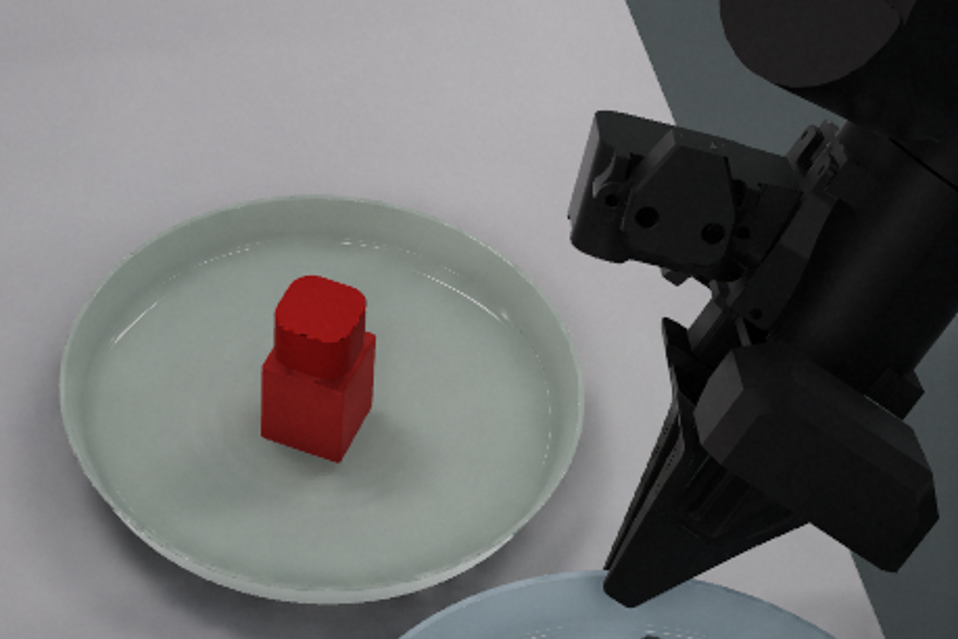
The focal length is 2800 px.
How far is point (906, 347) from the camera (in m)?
0.768
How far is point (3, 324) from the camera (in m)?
1.009
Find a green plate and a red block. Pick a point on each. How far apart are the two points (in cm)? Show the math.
Green plate: pixel (184, 379), depth ≈ 98.6 cm
Red block: pixel (316, 414), depth ≈ 94.8 cm
Gap in the image plane ≈ 4.9 cm
Depth gap = 98.6 − 94.8 = 3.8 cm
Straight-line distance = √(gap in the image plane² + depth gap²) = √(4.9² + 3.8²) = 6.2 cm
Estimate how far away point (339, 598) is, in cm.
91.2
